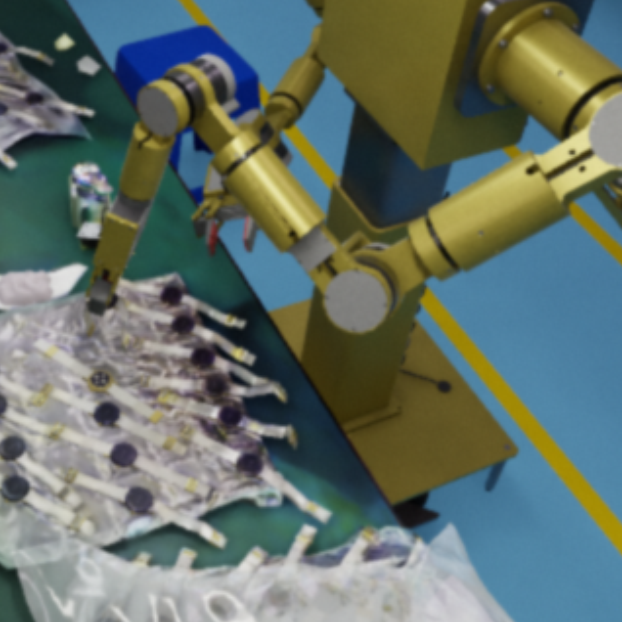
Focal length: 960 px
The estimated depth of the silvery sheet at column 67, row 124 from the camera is 1.70 metres.
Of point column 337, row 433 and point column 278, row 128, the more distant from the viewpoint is point column 278, row 128.
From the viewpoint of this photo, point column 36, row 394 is 1.30 metres away.
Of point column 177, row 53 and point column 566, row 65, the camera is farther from point column 177, row 53.
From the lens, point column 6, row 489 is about 1.19 metres away.
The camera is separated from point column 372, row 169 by 1.46 metres.
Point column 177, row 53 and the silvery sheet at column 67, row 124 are 0.75 metres apart.
